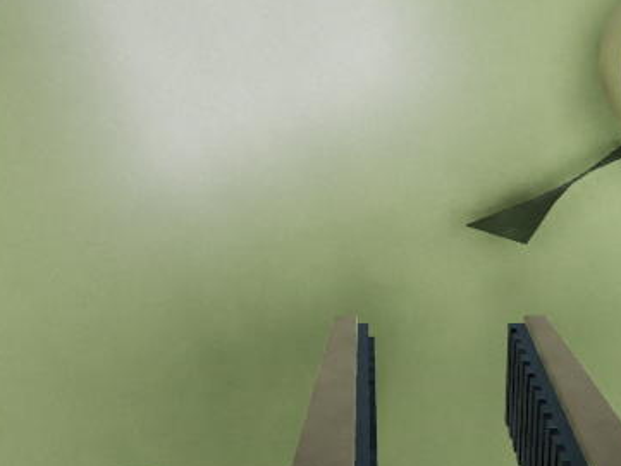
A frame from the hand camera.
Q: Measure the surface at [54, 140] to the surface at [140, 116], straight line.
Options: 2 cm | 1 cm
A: 2 cm
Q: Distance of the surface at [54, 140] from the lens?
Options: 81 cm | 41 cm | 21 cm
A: 21 cm
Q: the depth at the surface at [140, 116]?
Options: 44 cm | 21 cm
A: 21 cm
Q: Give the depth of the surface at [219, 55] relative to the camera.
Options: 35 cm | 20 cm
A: 20 cm
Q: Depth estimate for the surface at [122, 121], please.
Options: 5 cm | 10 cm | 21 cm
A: 21 cm
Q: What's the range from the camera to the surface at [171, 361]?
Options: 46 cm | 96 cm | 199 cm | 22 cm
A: 22 cm
